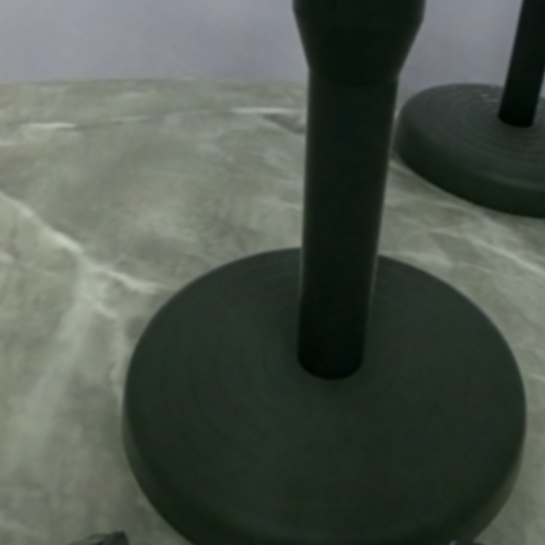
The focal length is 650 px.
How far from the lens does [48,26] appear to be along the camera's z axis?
42.3 centimetres

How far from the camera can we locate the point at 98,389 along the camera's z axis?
18.4cm

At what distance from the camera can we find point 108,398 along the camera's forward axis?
0.181 meters

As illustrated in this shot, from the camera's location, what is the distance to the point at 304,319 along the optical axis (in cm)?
15.4

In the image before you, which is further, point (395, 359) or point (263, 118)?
point (263, 118)

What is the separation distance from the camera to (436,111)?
292mm

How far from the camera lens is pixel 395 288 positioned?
0.629 feet

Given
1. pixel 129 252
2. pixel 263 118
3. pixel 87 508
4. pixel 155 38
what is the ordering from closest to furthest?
1. pixel 87 508
2. pixel 129 252
3. pixel 263 118
4. pixel 155 38

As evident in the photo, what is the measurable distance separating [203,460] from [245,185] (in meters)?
0.149

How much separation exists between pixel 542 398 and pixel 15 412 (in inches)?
6.17

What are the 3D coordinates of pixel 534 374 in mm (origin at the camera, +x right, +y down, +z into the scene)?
(81, 31, 189)

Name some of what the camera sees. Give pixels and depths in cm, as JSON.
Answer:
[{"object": "black stand", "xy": [292, 367], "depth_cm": 16.4}]

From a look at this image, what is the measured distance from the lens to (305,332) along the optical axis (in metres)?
0.156

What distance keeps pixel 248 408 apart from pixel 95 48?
14.07 inches

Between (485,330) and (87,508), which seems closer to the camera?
(87,508)

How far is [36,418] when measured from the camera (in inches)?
6.88

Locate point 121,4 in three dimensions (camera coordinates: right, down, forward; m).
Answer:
(-0.102, -0.183, 0.409)

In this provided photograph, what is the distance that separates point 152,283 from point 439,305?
97mm
